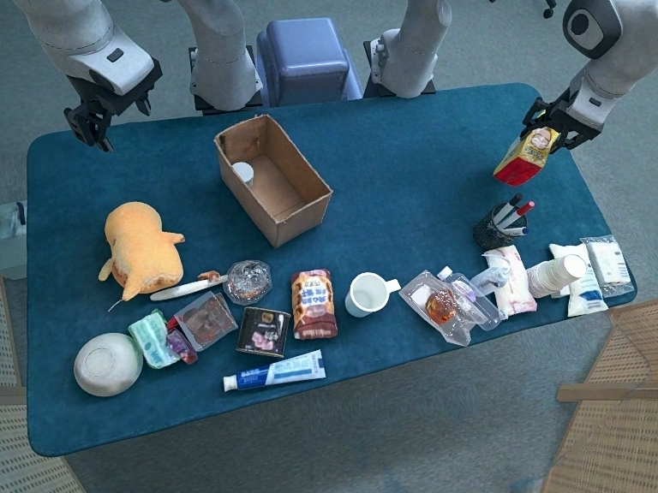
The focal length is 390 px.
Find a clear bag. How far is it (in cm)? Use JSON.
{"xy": [442, 298], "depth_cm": 84.6}
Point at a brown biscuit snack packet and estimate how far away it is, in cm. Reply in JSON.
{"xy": [313, 311], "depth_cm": 81.8}
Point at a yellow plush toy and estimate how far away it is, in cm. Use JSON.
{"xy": [142, 243], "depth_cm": 75.9}
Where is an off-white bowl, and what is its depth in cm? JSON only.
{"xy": [110, 368], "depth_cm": 71.2}
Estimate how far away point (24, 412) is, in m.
1.258
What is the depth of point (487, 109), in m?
1.149
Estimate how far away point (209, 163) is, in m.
0.957
